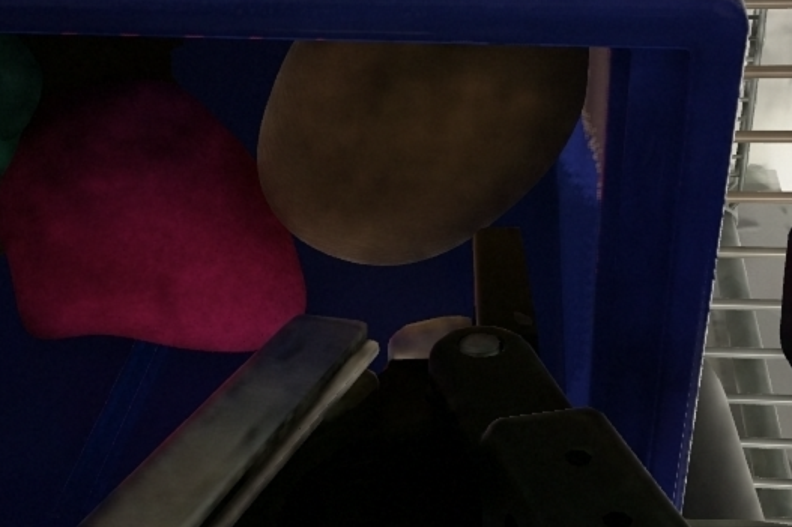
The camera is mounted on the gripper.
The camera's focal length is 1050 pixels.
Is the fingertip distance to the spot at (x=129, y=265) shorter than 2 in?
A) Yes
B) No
B) No
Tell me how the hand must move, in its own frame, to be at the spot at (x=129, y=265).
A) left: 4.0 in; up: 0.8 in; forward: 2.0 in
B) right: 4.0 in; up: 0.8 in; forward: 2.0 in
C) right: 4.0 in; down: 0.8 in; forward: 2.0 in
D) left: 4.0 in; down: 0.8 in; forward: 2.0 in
D) left: 4.0 in; down: 0.8 in; forward: 2.0 in
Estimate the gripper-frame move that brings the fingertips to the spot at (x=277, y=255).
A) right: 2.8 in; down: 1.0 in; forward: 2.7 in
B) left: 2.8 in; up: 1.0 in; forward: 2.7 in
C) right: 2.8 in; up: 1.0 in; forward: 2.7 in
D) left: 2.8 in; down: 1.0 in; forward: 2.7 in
D) left: 2.8 in; down: 1.0 in; forward: 2.7 in
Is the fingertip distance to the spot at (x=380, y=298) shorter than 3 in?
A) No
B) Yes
A) No
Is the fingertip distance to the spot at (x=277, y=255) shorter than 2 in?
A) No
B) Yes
A) No
